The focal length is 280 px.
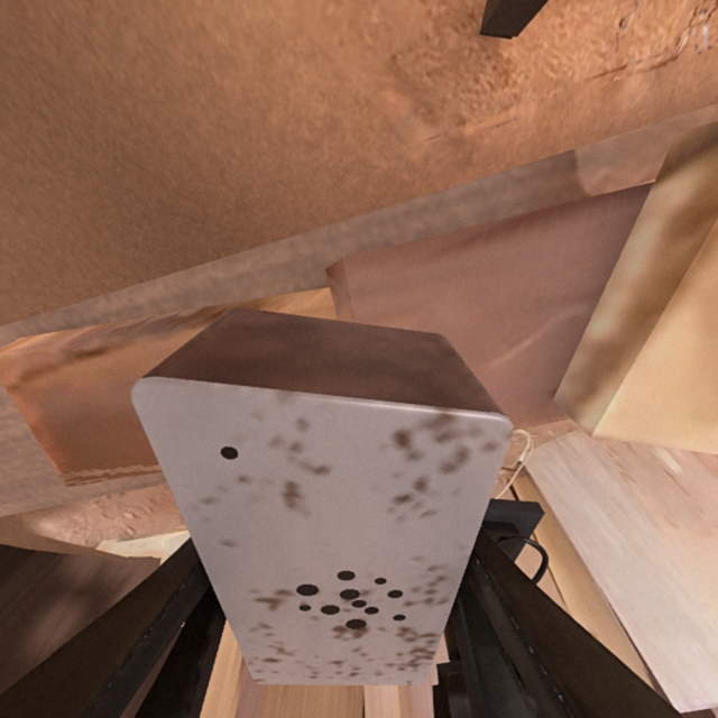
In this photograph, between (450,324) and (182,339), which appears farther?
(182,339)

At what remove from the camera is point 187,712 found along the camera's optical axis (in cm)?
6.3

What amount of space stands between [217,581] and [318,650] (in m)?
0.05

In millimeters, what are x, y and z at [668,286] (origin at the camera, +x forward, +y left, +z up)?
(117, -128, 30)

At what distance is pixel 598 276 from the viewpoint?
14.5 cm

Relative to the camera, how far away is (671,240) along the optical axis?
4.60 inches

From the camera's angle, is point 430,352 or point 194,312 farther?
point 194,312

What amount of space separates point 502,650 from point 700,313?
0.15 meters

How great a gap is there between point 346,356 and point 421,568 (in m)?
0.05

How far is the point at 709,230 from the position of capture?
104 mm

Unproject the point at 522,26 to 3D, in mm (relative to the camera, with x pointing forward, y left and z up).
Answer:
(365, -212, 432)

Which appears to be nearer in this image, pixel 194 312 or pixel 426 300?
pixel 426 300

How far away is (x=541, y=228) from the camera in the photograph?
13.5 centimetres

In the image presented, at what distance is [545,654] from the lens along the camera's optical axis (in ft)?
0.15

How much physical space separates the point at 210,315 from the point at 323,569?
6.63 inches

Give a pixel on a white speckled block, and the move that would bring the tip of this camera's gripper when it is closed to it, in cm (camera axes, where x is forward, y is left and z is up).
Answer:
[303,522], offset (-4.0, 0.6, 1.6)

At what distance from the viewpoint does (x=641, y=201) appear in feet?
0.42

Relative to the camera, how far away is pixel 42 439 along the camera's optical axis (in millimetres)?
228
